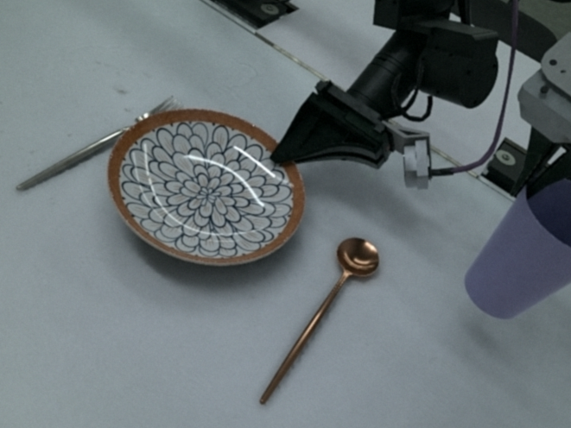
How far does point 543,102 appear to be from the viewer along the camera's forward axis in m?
0.258

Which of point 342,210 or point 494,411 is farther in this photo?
point 342,210

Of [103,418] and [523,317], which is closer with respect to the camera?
[103,418]

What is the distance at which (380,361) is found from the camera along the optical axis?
0.461 metres

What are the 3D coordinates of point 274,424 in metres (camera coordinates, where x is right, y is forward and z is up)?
(-0.009, 0.403, -0.175)

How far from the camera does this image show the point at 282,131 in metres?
0.636

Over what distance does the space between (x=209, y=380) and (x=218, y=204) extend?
180 millimetres

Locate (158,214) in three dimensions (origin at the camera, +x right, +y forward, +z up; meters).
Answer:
(-0.124, 0.477, 0.000)

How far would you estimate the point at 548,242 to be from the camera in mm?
360

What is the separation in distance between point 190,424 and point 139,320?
0.330ft

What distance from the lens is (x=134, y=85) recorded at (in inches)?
24.61

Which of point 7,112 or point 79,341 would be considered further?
point 7,112

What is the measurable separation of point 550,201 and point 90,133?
483 mm

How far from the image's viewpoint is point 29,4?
679 millimetres

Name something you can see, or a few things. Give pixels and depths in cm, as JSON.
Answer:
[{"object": "silver utensil", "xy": [70, 161], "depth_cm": 51.6}, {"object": "purple cup", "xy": [561, 233], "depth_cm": 43.1}, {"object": "white patterned bowl", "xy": [184, 167], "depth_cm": 52.5}, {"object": "copper spoon", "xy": [358, 255], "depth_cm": 53.2}]

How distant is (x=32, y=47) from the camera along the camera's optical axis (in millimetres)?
626

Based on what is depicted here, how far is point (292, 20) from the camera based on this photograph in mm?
812

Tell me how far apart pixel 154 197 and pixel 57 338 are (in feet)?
0.511
